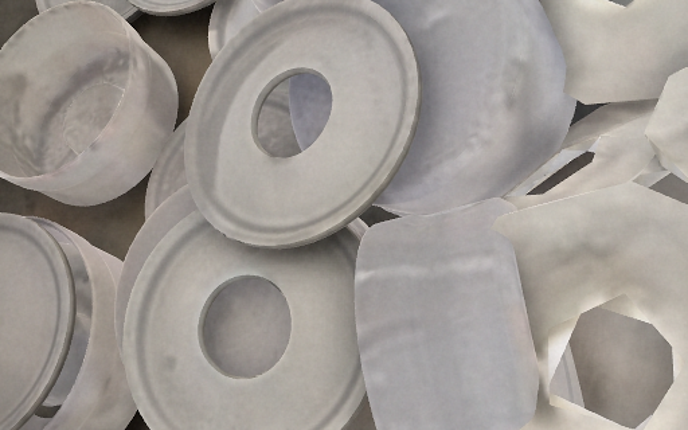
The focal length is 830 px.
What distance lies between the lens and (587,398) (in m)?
0.17

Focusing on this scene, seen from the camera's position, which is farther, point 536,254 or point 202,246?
point 202,246

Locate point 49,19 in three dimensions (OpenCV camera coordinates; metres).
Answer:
(-0.084, -0.056, 0.235)

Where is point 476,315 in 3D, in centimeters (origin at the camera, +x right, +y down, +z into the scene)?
(1.9, 1.5, 12.1)

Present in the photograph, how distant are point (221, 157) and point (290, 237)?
2.7cm

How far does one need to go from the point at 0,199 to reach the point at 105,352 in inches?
3.64

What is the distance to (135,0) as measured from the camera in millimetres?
244

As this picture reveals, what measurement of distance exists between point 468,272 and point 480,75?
0.04 meters

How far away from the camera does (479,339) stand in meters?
0.12

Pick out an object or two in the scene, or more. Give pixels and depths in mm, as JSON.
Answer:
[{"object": "white cap", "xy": [445, 300], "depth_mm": 124}, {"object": "light grey washer", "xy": [225, 164], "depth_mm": 169}]

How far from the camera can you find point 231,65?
0.584 ft

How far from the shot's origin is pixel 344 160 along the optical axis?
0.15 m

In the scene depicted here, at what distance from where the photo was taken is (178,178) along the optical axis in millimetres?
218

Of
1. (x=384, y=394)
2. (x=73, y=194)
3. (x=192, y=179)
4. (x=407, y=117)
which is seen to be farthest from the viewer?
(x=73, y=194)

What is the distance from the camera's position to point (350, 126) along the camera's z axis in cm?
15.6

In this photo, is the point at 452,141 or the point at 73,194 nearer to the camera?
the point at 452,141

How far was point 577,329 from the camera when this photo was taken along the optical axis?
0.17m

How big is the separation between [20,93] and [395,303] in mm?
163
